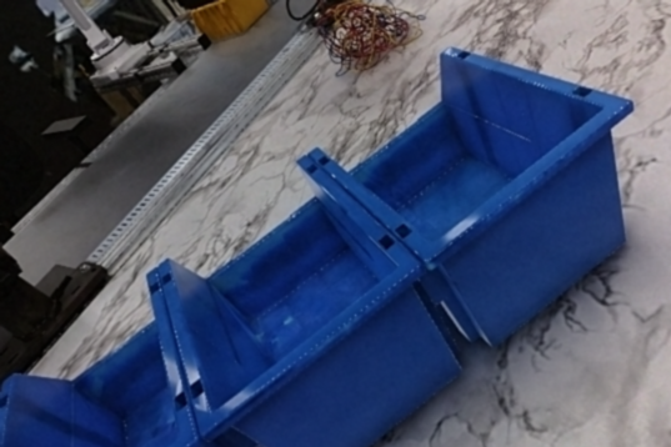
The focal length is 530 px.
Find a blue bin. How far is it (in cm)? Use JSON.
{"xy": [261, 365], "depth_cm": 44.2}
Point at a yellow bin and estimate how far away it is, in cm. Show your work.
Pixel: (209, 20)
Edges: (194, 27), (267, 5)
Span in the image = √((267 − 194)² + (27 − 5)²) = 76 px
Actual span ≈ 19.0 cm
Distance = focal length × actual span ÷ span in the image = 530 × 19.0 ÷ 76 = 132.5 cm
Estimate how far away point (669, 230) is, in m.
0.374
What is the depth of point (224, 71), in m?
1.114
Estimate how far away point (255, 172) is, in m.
0.728
